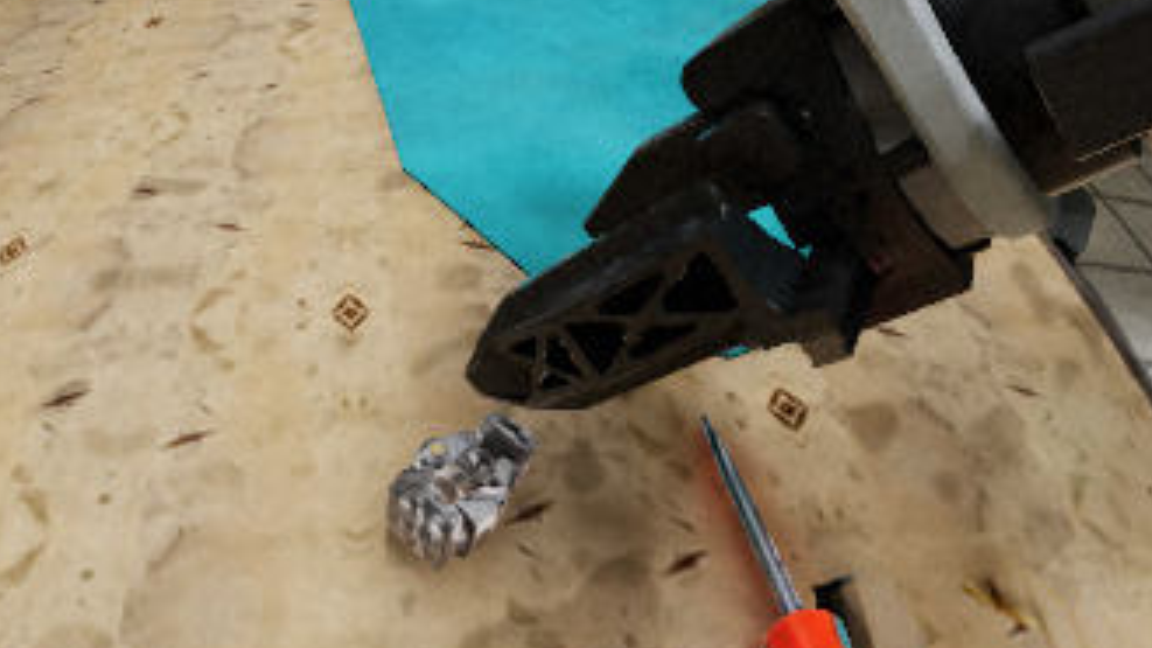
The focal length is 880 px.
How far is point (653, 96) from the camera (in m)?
0.398
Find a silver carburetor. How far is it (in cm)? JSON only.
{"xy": [442, 492], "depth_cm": 20.6}
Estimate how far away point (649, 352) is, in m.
0.152
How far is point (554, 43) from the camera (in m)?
0.437
